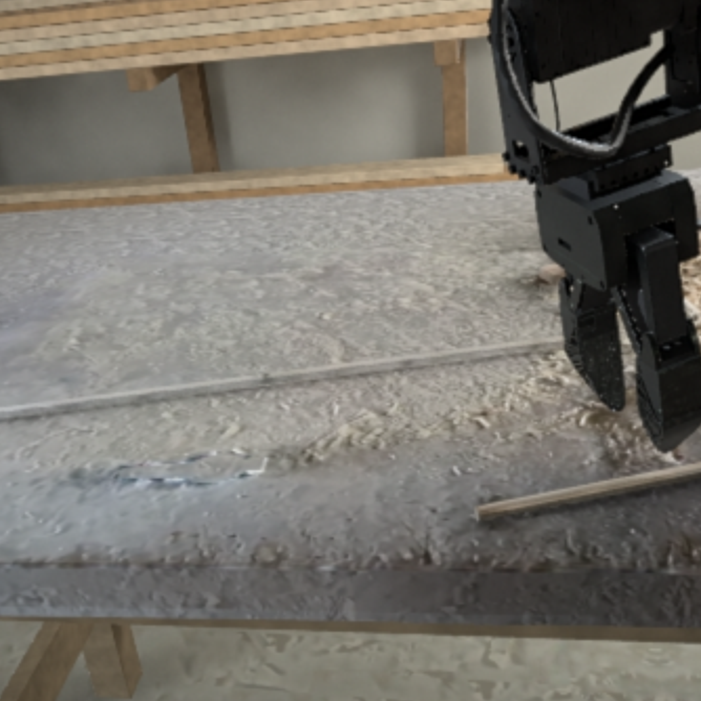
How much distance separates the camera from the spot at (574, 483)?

653 mm.

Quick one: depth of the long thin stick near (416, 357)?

834 mm.

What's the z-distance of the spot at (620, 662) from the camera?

1706 mm.

